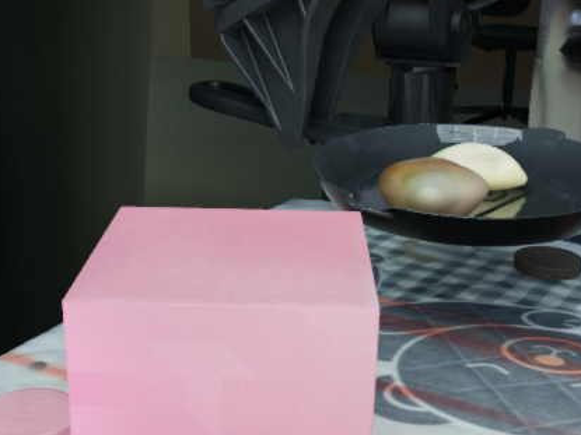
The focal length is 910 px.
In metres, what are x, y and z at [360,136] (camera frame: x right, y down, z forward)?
(0.039, -0.046, 0.513)

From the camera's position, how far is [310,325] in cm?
28.3

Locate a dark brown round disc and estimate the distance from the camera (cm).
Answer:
(556, 262), 57.7 cm

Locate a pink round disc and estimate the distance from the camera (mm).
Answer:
[46, 424], 381 mm

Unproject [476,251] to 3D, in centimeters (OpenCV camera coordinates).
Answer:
(12.7, 2.3, 62.0)

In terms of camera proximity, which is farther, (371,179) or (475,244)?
(371,179)

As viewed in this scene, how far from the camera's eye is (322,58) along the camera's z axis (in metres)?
0.524

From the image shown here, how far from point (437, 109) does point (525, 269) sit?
1.011 ft

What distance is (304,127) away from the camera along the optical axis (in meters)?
0.517

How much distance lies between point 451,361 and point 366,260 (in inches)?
6.34

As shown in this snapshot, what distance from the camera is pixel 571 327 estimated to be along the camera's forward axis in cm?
50.2

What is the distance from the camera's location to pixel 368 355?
0.286 meters

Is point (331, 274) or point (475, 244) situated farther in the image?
point (475, 244)

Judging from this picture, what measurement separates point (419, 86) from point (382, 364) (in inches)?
17.42

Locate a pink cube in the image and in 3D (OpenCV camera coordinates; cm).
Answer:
[223,392], at (-2.2, 5.7, 29.1)

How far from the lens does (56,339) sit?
18.78 inches

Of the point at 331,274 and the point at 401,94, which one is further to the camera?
the point at 401,94

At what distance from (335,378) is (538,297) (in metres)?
0.288

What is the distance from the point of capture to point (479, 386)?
1.427 ft

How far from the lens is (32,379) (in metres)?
0.434
